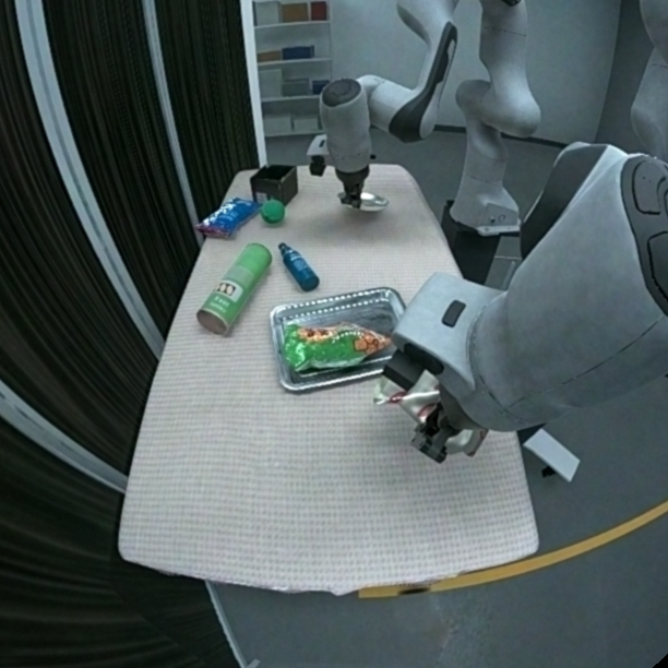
| spatial distance the blue package seen at (227,218) to the blue bottle seen at (303,279) | 13 inches |
| the green cylindrical can seen at (252,259) camera range | 26 inches |
| the blue bottle seen at (303,279) range from camera | 26 inches |
